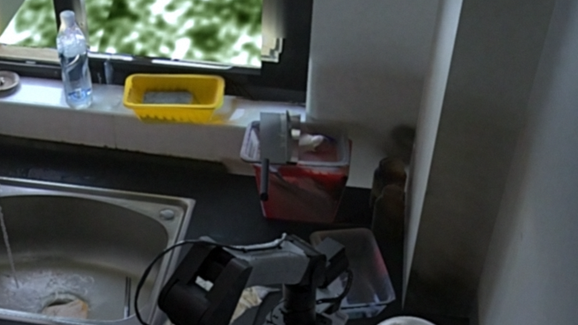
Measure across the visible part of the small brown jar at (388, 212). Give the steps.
Actual size ≈ 12.7 cm
Edge pixels: (384, 241), (393, 185)
Size in pixels = √((393 - 384)² + (241 - 185)²) = 57 px
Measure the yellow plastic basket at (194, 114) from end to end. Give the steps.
Actual size ≈ 22.0 cm
Edge pixels: (123, 98), (223, 99)
Size in pixels = √((223 - 123)² + (99 - 98)²) = 100 px
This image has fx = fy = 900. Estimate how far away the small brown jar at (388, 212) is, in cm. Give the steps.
Distance from the camera = focal length · actual size / size in pixels = 900 · 12.7 / 57 = 200.5 cm
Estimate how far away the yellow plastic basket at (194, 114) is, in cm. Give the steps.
Distance from the camera = focal length · actual size / size in pixels = 900 · 22.0 / 100 = 198.0 cm
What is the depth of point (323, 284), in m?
1.534
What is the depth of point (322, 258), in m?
1.445
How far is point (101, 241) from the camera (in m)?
2.104
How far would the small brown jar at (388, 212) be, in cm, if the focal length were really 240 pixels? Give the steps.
Distance from the camera = focal length · actual size / size in pixels = 240 · 12.7 / 57 = 53.5 cm
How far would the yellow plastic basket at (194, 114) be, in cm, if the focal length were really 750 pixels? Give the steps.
Distance from the camera = focal length · actual size / size in pixels = 750 · 22.0 / 100 = 165.0 cm
